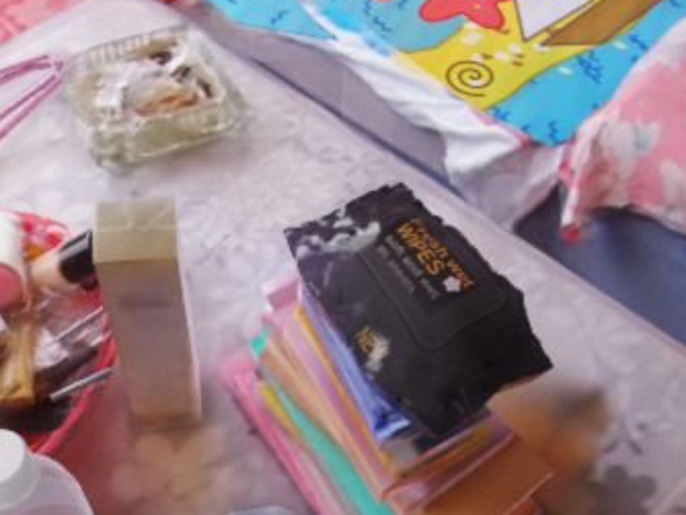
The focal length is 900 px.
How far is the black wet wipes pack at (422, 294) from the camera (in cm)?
60.9
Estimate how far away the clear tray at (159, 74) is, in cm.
88.2
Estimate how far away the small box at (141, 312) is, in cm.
57.9
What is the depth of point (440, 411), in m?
0.549
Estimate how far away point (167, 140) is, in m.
0.866
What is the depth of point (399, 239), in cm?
59.9
